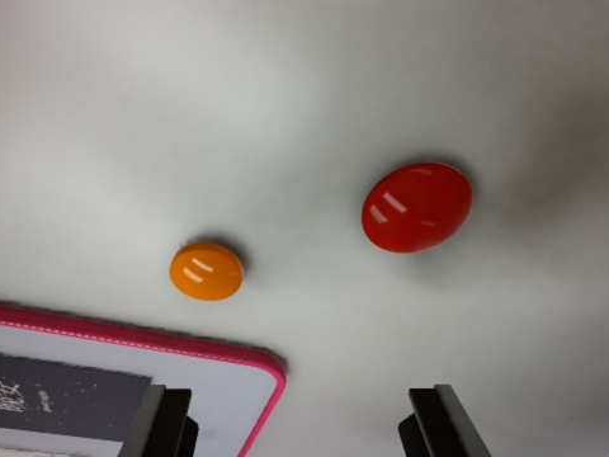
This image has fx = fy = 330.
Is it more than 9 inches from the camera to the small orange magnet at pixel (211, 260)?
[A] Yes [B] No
[B] No
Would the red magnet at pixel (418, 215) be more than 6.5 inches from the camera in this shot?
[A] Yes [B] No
[B] No
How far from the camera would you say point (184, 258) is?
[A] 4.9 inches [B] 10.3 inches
[A] 4.9 inches
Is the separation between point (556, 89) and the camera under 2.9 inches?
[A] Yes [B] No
[B] No
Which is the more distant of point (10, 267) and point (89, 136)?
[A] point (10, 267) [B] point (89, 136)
[A] point (10, 267)
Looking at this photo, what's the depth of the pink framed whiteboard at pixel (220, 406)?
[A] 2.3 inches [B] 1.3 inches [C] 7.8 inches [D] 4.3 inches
[C] 7.8 inches
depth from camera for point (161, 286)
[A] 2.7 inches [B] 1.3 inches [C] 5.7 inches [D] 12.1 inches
[C] 5.7 inches
